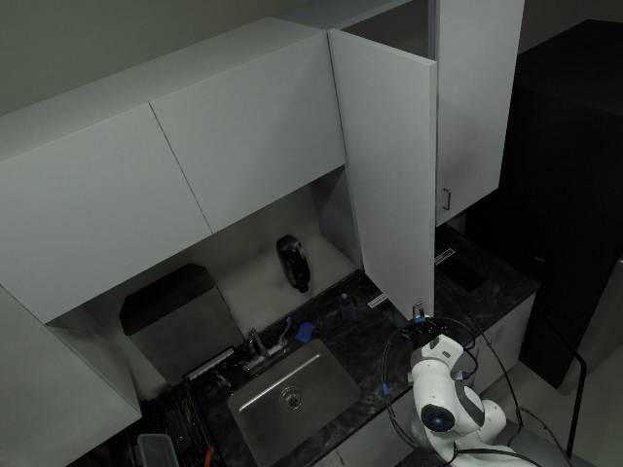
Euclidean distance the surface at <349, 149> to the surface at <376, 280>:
2 feet
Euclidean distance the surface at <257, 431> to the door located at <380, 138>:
5 feet
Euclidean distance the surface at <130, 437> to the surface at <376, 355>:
4 feet
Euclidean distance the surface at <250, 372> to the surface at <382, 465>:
3 feet
